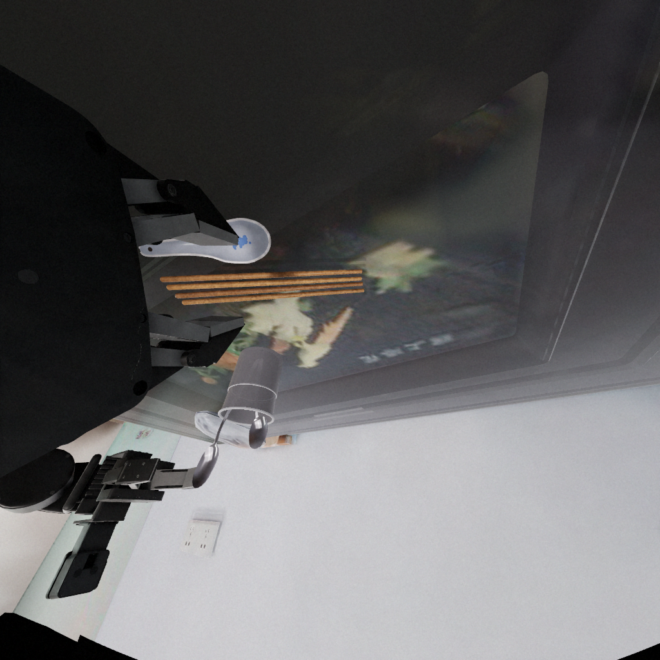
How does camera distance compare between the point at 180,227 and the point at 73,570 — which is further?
the point at 73,570

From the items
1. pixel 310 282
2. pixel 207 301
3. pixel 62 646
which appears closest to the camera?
pixel 62 646

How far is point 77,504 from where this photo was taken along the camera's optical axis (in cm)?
36.6

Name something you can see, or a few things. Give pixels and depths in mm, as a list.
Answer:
- metal spoon (261, 430): 304 mm
- grey cup (257, 361): 350 mm
- wooden chopstick (287, 273): 249 mm

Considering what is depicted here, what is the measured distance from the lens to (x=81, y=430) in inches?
2.18

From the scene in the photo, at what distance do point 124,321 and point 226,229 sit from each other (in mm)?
92

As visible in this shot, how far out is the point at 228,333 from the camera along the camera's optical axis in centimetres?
14.0

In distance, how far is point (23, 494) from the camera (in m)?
0.320

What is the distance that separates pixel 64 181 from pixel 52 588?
0.540 metres

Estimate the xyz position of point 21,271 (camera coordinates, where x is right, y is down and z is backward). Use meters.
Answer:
(-0.063, -0.012, -0.045)

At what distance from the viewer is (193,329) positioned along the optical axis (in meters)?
0.109

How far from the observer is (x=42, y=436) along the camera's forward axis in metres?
0.048

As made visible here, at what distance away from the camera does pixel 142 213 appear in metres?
0.107

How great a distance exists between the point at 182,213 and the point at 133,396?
0.090m

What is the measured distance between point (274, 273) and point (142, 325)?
0.191m

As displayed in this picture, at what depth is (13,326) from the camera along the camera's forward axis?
44 millimetres

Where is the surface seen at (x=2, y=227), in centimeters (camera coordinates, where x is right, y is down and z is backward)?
(-6.3, -2.0, -4.2)

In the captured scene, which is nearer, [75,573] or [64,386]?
[64,386]
